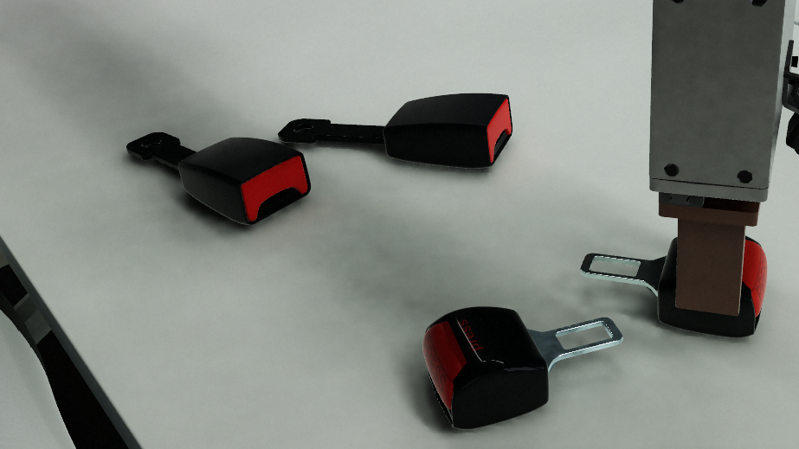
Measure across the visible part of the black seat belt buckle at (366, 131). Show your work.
Actual span ~ 16.0 cm
Edge pixels: (280, 131), (512, 131)
Apparent span = 512 - 280 = 232 px
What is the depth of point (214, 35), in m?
0.884
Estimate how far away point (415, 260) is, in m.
0.548
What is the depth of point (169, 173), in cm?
66.4
